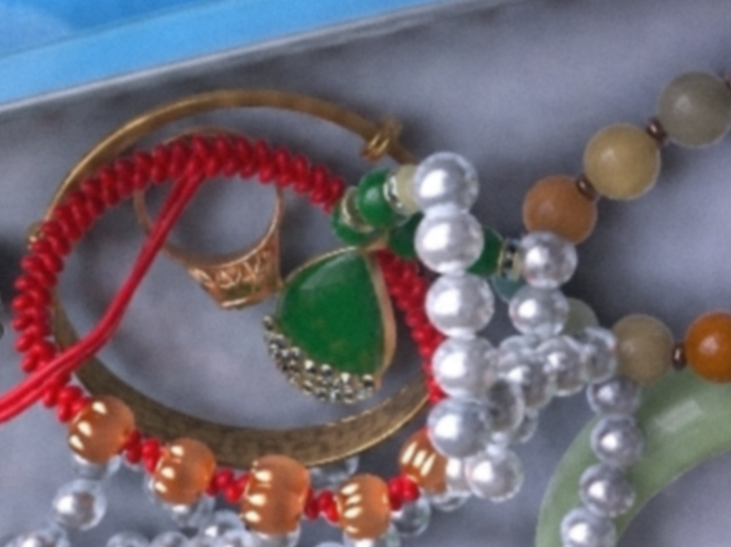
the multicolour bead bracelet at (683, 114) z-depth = 14.3 cm
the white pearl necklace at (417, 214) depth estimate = 15.4 cm
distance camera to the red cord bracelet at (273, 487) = 15.7 cm
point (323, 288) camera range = 15.9 cm
